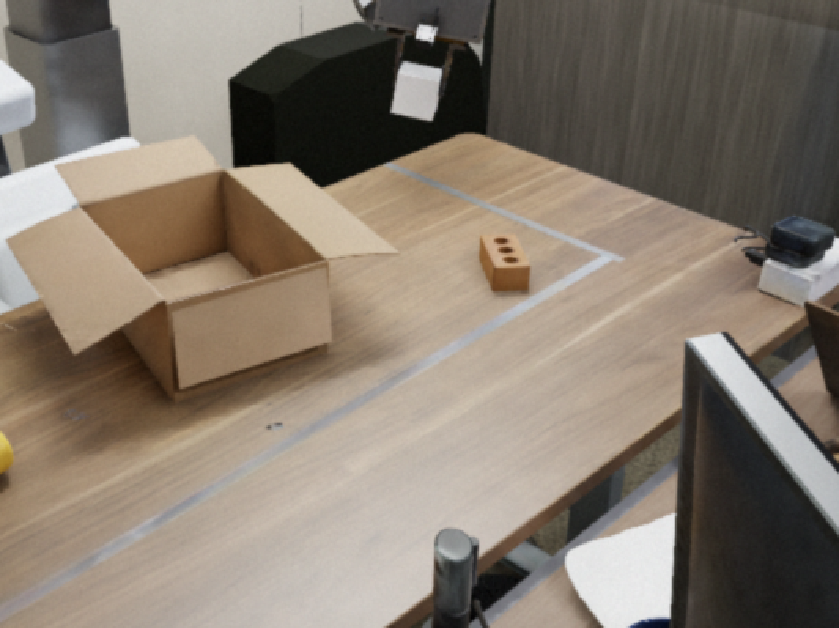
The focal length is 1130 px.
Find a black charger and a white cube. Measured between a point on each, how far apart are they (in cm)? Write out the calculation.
Black charger: pixel (802, 243), depth: about 147.0 cm
White cube: pixel (417, 98), depth: about 173.3 cm
Difference in the image plane: about 53.9 cm
Depth difference = 173.3 - 147.0 = 26.3 cm
Distance = sqrt(difference in the image plane^2 + depth difference^2) = sqrt(53.9^2 + 26.3^2) = 60.0 cm
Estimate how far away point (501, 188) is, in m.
1.83
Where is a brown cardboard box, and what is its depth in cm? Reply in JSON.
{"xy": [224, 257], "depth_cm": 161.2}
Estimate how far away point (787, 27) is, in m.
2.65
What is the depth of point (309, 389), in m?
1.34
